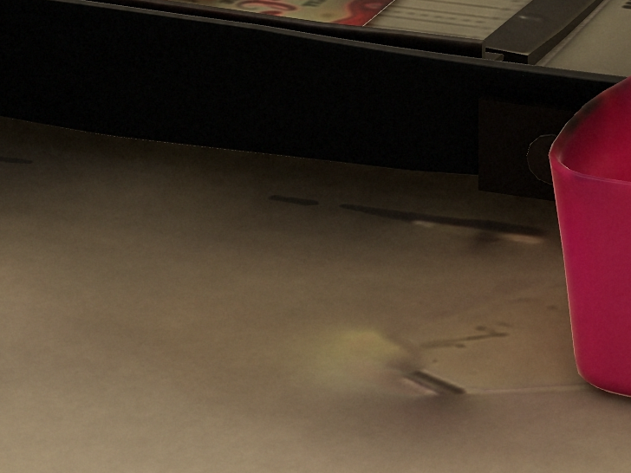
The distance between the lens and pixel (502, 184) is 33 inches.
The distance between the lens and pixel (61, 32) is 35 inches.
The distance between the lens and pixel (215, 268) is 33 inches.
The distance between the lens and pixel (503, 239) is 34 inches.
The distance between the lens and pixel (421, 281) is 33 inches.
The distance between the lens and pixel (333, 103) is 34 inches.
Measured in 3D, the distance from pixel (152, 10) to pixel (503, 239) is 5 inches.
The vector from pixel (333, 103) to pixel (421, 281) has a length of 3 inches.
